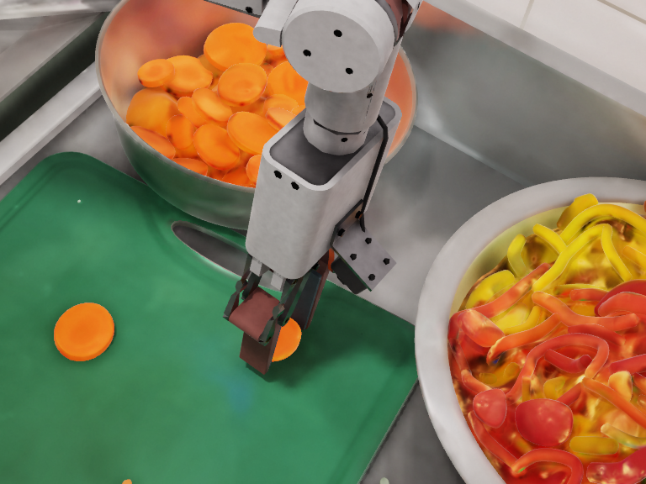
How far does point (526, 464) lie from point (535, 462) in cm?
1.0

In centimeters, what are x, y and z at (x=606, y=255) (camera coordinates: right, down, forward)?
(18.8, 0.9, 85.1)

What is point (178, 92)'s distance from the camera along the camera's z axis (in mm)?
957

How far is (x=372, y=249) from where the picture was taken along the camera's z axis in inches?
29.36

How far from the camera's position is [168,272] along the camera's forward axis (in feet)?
2.912

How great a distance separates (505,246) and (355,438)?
17.5 centimetres

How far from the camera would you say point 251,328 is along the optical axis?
2.505 feet

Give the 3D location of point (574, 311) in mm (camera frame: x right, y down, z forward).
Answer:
(165, 46, 844)

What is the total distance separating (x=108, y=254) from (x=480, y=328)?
0.268m

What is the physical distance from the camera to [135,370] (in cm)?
83.4

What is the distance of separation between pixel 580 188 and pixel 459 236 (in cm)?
10.8

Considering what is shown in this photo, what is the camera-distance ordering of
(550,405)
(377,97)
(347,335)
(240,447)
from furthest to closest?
(347,335), (240,447), (550,405), (377,97)

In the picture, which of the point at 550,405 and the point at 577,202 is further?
the point at 577,202

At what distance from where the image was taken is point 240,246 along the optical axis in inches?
35.96

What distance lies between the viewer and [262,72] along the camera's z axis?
94.6 cm

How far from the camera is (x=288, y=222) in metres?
0.693

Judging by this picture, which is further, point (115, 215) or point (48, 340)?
point (115, 215)
